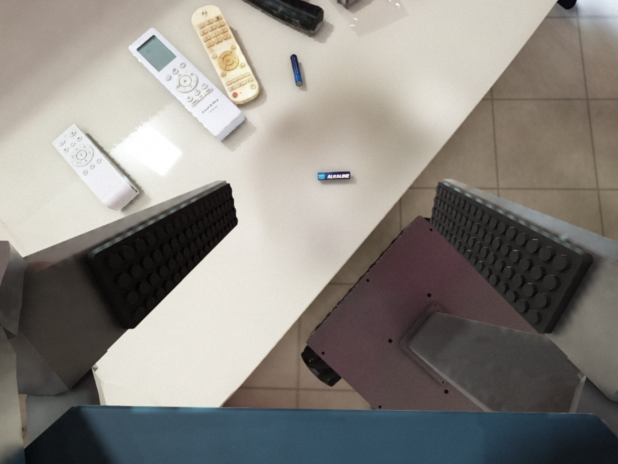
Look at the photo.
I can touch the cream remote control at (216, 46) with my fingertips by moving 16.4 centimeters left, 13.1 centimeters up and 30.5 centimeters forward.
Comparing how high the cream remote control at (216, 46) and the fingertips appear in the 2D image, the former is higher.
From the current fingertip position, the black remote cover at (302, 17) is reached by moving 4.8 centimeters left, 17.4 centimeters up and 35.3 centimeters forward.
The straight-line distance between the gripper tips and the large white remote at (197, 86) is 33.7 centimeters.
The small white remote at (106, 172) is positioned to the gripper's left.
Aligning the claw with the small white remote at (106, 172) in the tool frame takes 29.7 centimeters left and 2.0 centimeters down.
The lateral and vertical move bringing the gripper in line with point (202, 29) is 18.4 centimeters left and 15.2 centimeters up.
